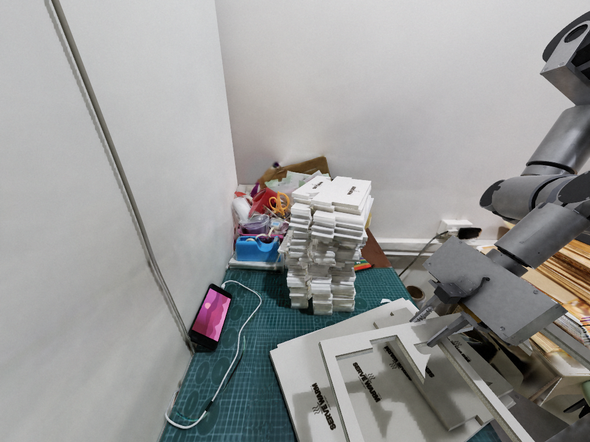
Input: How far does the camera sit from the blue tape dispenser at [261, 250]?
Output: about 73.4 cm
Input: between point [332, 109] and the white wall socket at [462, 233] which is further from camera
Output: the white wall socket at [462, 233]
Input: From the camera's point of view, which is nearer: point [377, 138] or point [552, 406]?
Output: point [377, 138]
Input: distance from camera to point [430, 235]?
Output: about 107.2 cm
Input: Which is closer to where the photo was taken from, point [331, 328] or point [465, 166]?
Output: point [331, 328]
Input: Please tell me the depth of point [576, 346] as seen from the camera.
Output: about 33.4 cm
